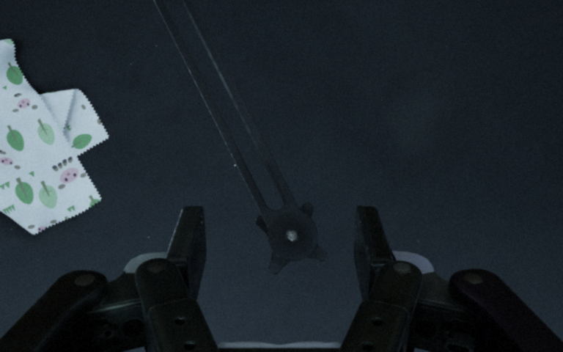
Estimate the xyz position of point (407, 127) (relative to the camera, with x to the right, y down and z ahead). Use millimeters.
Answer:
(114, -44, 527)

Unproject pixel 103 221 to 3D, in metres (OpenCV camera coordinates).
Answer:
(-0.157, 0.040, 0.514)

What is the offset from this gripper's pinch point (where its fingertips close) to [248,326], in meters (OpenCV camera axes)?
(-0.028, 0.112, 0.293)

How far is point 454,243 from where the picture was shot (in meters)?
0.51

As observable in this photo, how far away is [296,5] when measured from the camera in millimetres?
541

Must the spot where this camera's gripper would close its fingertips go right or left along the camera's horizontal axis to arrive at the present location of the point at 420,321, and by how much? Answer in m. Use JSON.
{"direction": "right", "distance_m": 0.038}

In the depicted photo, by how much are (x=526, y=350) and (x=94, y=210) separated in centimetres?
44.4

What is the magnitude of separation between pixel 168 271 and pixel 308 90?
0.39 m

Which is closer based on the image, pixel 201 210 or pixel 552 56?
pixel 201 210

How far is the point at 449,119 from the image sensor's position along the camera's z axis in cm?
52.8

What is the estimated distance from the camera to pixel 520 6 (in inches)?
21.34

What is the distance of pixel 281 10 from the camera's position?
0.54 meters

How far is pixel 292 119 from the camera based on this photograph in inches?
20.74

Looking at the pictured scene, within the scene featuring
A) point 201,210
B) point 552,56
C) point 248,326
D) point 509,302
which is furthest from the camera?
point 552,56

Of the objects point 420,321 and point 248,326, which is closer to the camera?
point 420,321

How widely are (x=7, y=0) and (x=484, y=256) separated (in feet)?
1.61

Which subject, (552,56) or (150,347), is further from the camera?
(552,56)

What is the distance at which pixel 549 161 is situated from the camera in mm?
524

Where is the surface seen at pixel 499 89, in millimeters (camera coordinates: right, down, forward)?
(199, -79, 532)

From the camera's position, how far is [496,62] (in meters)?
0.54

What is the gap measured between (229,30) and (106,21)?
0.11 m

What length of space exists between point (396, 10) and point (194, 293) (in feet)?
1.40

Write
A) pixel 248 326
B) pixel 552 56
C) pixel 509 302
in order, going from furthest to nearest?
pixel 552 56 → pixel 248 326 → pixel 509 302

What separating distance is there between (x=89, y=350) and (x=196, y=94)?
39.3cm

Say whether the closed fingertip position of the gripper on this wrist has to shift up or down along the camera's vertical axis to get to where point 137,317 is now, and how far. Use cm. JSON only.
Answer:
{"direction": "down", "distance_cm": 2.0}

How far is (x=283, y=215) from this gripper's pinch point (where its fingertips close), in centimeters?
7.8

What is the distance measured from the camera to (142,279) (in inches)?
6.14
